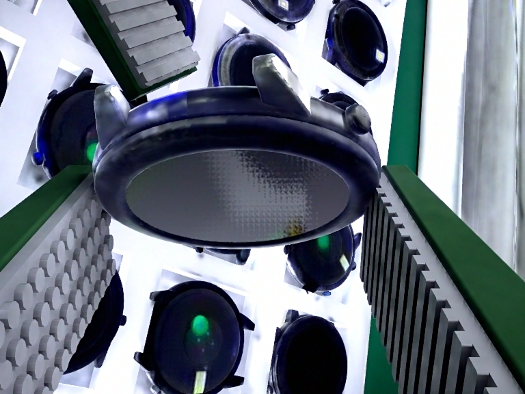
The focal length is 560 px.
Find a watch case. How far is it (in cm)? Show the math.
Pixel: (239, 183)
Opposite edges: (94, 184), (369, 132)
Span in the image = sqrt((369 - 94)^2 + (184 - 132)^2) = 280 px
Real span: about 4.5 cm
Depth = focal length * real span / span in the image = 560 * 4.5 / 280 = 9.0 cm
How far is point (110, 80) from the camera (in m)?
0.23
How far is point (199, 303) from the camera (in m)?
0.24
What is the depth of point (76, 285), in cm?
9.0
